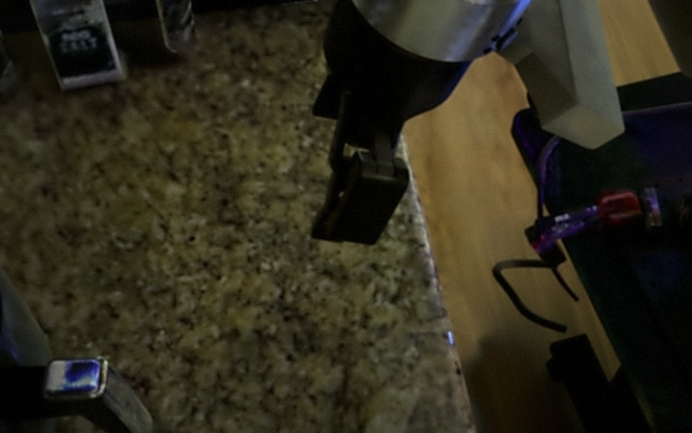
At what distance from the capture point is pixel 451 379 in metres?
0.814

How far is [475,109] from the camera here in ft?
6.959

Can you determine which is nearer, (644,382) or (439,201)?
(644,382)

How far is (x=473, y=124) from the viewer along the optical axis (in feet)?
6.891

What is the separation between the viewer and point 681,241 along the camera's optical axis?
3.407 ft

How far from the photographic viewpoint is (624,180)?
109.6 cm

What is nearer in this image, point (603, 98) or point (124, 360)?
point (603, 98)

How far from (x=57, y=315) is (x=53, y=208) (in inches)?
4.42

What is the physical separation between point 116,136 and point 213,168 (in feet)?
0.341

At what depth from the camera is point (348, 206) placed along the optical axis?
498 mm

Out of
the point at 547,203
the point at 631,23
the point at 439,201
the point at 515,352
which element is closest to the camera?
the point at 547,203

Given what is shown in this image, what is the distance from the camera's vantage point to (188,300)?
0.850 m

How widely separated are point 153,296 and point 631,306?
0.498 meters

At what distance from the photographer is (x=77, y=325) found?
2.741 ft

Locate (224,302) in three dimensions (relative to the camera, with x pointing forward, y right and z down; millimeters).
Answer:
(849, -107, 76)

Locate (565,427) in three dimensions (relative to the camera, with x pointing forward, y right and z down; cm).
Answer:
(174.0, 39.8, 38.1)

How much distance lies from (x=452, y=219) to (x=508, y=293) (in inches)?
26.93
